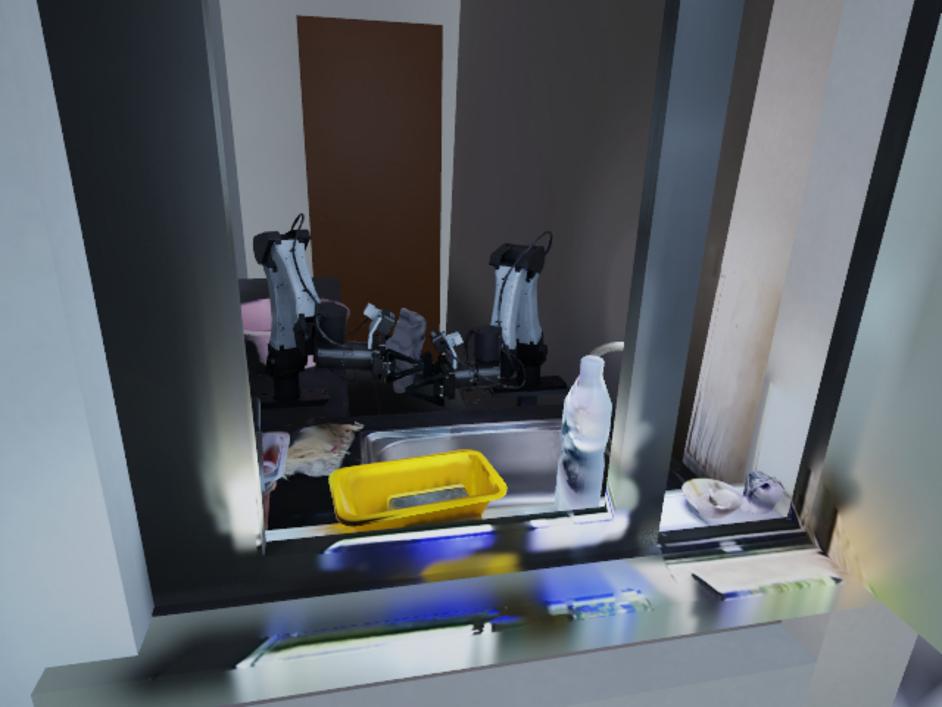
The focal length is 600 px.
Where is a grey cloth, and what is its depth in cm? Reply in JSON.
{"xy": [415, 324], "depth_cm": 114.0}
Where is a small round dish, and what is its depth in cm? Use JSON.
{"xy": [719, 501], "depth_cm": 86.0}
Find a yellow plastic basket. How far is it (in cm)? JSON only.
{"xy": [355, 508], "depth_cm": 80.7}
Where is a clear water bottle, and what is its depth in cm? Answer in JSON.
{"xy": [589, 414], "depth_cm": 76.3}
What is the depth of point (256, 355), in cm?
160.7
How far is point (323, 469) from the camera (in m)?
1.177
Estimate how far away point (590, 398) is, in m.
0.763
